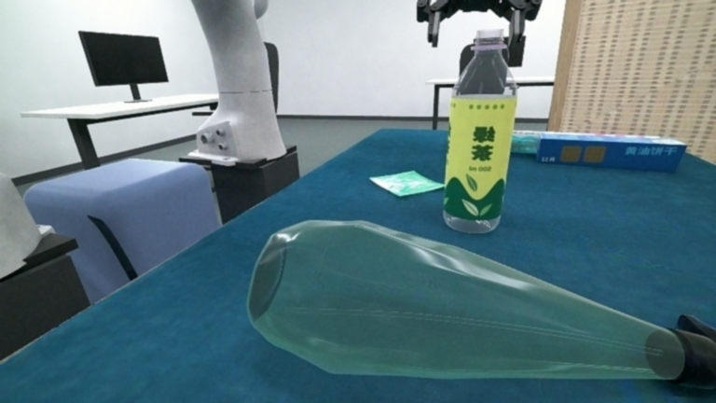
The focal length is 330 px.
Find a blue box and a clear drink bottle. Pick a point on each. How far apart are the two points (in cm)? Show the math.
Blue box: at (658, 153), depth ≈ 55.3 cm
Clear drink bottle: at (475, 205), depth ≈ 36.3 cm
Gap in the image plane ≈ 38.6 cm
Depth gap = 55.3 − 36.3 = 19.0 cm
Distance = √(gap in the image plane² + depth gap²) = √(38.6² + 19.0²) = 43.0 cm
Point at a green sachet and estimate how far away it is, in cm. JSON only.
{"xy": [407, 182], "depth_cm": 54.5}
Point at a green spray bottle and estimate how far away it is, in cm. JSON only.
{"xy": [413, 324], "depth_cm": 16.7}
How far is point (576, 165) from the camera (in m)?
0.61
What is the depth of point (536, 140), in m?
0.68
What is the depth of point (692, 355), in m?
0.18
